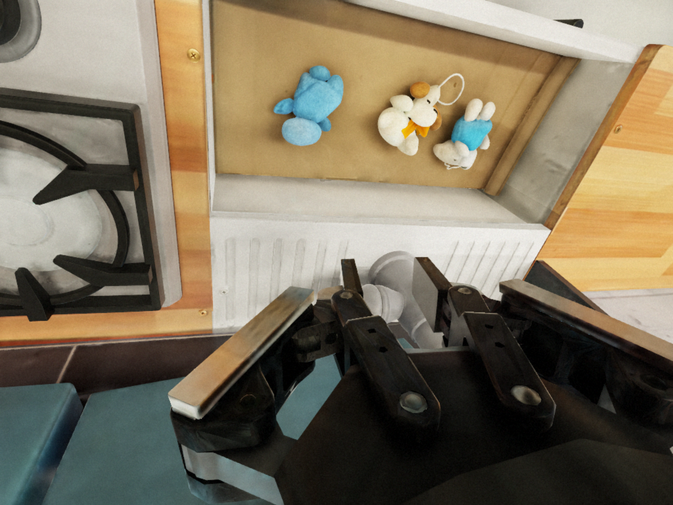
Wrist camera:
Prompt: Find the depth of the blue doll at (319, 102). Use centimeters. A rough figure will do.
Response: The camera is 27 centimeters from the blue doll at (319, 102).

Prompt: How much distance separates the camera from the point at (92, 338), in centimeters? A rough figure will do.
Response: 27 centimeters.

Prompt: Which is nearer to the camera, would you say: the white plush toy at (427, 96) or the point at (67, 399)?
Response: The point at (67, 399), by the look of it.

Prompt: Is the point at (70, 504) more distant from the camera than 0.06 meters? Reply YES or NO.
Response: YES

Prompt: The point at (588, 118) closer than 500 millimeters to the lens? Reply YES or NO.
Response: YES

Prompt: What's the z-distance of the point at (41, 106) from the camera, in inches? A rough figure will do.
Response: That's 6 inches.

